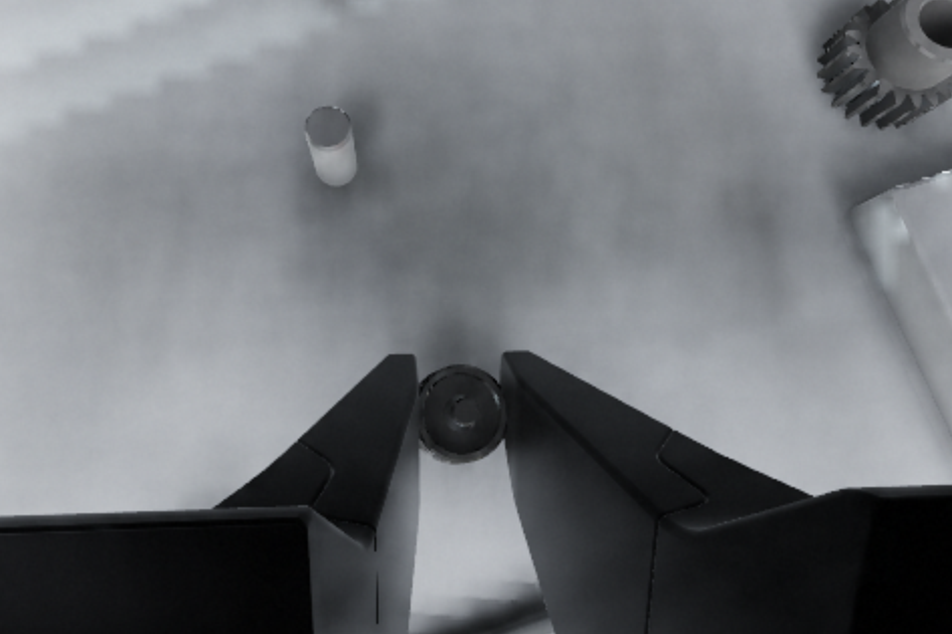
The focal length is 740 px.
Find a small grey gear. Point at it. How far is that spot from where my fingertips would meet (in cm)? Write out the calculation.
Where the fingertips would meet: pixel (447, 388), depth ≈ 11.1 cm
Small grey gear: pixel (888, 47), depth ≈ 13.2 cm
Forward = object depth - fingertip depth = 13.2 - 11.1 = 2.1 cm
Right of the fingertips ≈ 7.9 cm
Down from the fingertips ≈ -5.6 cm
Distance = sqrt(forward^2 + right^2 + down^2) = sqrt(2.1^2 + 7.9^2 + (-5.6)^2) = 9.9 cm
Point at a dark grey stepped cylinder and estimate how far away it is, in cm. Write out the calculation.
Position in the image: (463, 423)
Edges: (462, 364), (462, 462)
Size in the image = 462 - 364 = 98 px
Physical size ≈ 1.3 cm
Depth = focal length * physical size / size in the image = 740 * 1.3 / 98 = 9.8 cm
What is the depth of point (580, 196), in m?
0.139
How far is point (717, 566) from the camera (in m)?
0.050
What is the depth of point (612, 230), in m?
0.137
